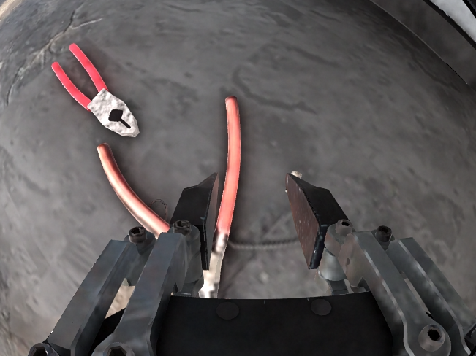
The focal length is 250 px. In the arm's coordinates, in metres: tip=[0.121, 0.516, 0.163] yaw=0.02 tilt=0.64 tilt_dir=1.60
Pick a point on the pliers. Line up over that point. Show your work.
Pliers: pixel (213, 276)
Going straight down, the gripper lands at: (247, 197)
Offset right in the image ≈ -0.026 m
Offset up in the image ≈ -0.063 m
Image right, in the arm's axes = (cos(yaw), sin(yaw)) = (cos(0.02), sin(0.02)) = (1.000, 0.020)
Image up, in the arm's axes = (-sin(yaw), cos(yaw)) = (-0.020, 1.000)
Move = offset right · image right + offset up · image up = -0.026 · (1.000, 0.020) + (-0.063) · (-0.020, 1.000) = (-0.025, -0.064) m
Goal = tip + move = (0.121, 0.516) + (-0.025, -0.064) = (0.096, 0.452) m
Distance to move = √((-0.025)² + (-0.064)²) = 0.069 m
Lined up to begin with (within 0.02 m)? 0.069 ≥ 0.02, so no
